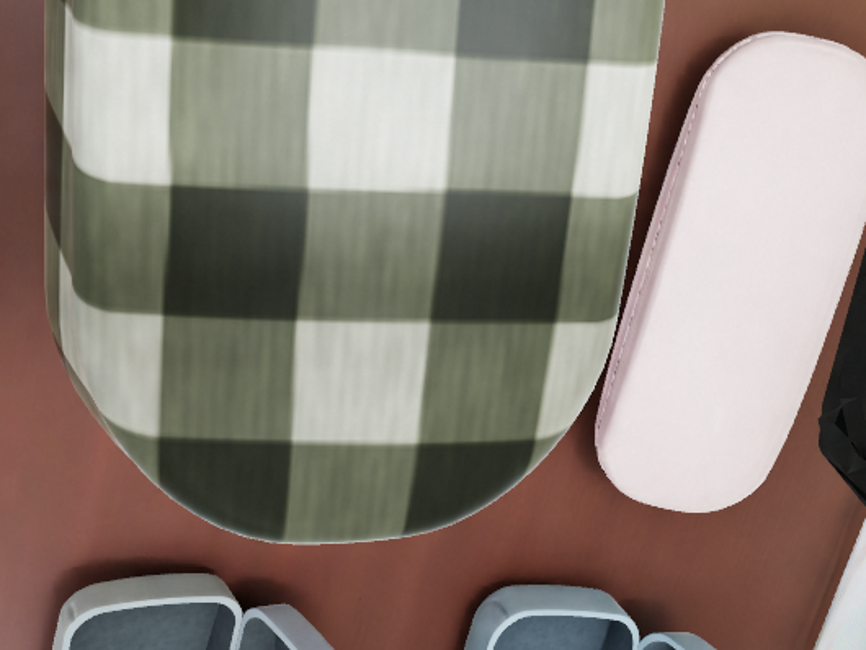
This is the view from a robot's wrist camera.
- How much distance separates the camera from the pink glasses case near (747,281)?
[A] 30.8 centimeters
[B] 21.2 centimeters
[C] 44.8 centimeters
[D] 14.6 centimeters
- [A] 30.8 centimeters
- How big is the pink glasses case near (747,281) along its longest side?
[A] 2.8 centimeters
[B] 4.9 centimeters
[C] 8.9 centimeters
[D] 15.9 centimeters
- [D] 15.9 centimeters
